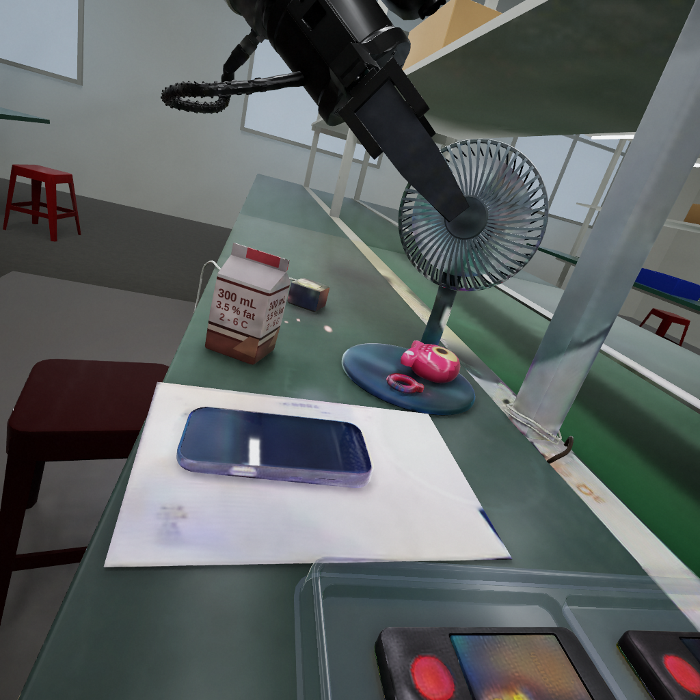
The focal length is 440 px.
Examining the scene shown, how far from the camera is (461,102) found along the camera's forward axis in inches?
52.34

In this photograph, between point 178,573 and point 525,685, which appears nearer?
point 525,685

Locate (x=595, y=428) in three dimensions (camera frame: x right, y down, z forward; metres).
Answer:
(0.345, 0.110, 0.617)

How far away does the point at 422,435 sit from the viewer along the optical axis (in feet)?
1.506

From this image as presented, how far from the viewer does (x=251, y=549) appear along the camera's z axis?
276 mm

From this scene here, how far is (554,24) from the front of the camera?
0.644m

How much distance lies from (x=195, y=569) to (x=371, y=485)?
0.501 ft

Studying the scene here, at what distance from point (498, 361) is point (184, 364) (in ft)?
1.776

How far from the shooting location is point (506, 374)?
28.72 inches

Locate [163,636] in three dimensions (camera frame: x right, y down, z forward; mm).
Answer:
(-93, 144, 219)

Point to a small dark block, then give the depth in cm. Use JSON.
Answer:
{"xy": [305, 293], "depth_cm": 73.8}

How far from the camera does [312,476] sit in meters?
0.342

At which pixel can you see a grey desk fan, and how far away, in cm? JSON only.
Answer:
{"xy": [489, 243], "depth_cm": 53.6}

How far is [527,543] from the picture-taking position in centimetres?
35.1

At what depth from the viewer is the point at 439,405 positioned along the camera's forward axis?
0.514 m

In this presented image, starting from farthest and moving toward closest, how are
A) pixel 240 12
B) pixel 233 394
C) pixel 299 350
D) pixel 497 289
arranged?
pixel 497 289, pixel 299 350, pixel 233 394, pixel 240 12

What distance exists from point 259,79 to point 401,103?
0.286 ft

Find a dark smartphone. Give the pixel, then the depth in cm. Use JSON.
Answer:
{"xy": [270, 447], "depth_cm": 35.7}

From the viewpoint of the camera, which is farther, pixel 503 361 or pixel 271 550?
pixel 503 361

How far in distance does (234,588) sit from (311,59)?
323mm
